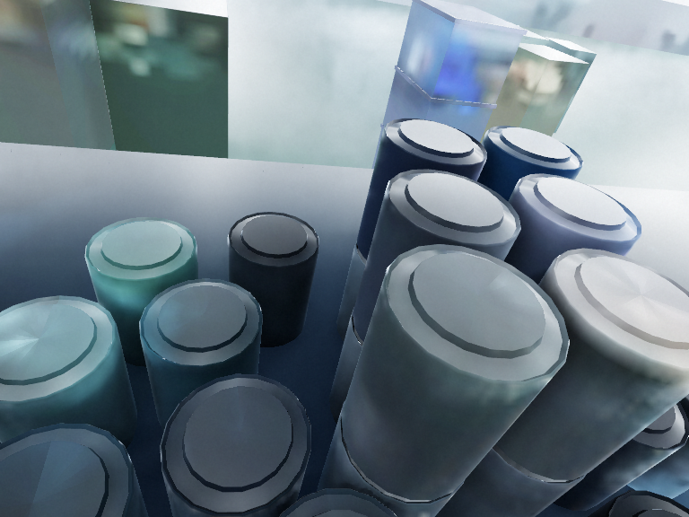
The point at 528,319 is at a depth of 128 mm.
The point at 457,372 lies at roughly 111 mm from the camera.
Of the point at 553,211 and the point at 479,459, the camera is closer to the point at 479,459.
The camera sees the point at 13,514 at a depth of 136 mm.
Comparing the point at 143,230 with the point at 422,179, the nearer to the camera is the point at 422,179.
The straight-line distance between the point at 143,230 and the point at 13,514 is 157 mm.
